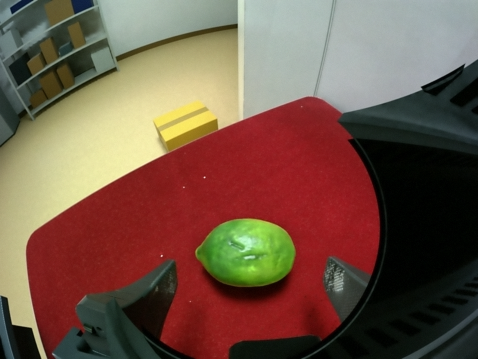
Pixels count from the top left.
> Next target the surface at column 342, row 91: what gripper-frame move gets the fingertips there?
190 mm to the right, 191 mm up and 249 mm forward in the hand's frame.
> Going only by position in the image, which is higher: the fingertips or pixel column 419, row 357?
The fingertips are higher in the image.
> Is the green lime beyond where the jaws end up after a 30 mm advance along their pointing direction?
No
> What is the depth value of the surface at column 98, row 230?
Somewhere near 215 mm.
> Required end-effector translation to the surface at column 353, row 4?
Go 177 mm to the right, 326 mm up and 147 mm forward.
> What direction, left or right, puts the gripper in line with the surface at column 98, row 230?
I'm going with left.
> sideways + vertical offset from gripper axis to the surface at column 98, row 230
In the tool frame, pointing the fingers straight at the surface at column 98, row 230 calls for a shift of 186 mm to the left and 18 mm down.
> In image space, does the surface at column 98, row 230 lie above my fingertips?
Yes.
